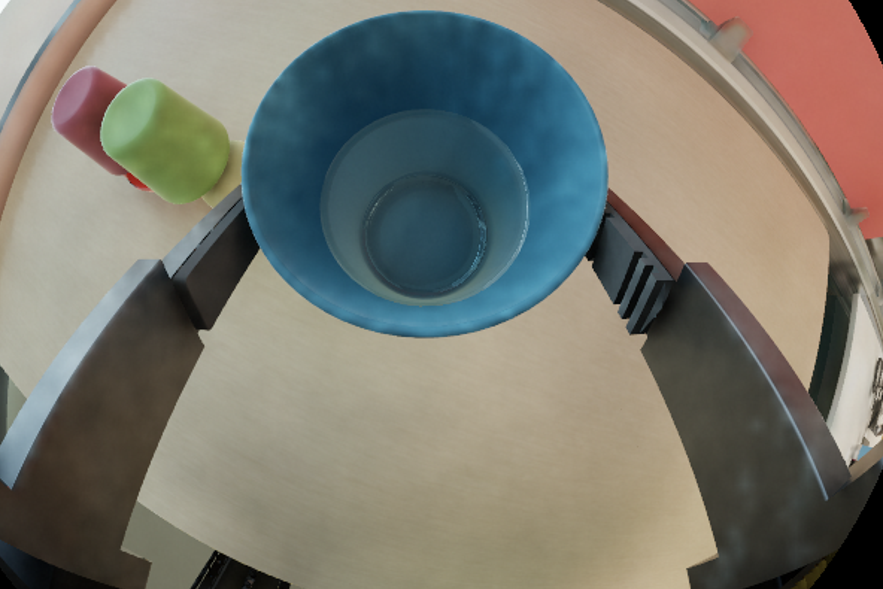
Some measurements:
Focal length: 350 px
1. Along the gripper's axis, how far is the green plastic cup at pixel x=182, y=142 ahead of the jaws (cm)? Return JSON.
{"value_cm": 9.8}
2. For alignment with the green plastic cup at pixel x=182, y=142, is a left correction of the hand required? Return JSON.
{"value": true}
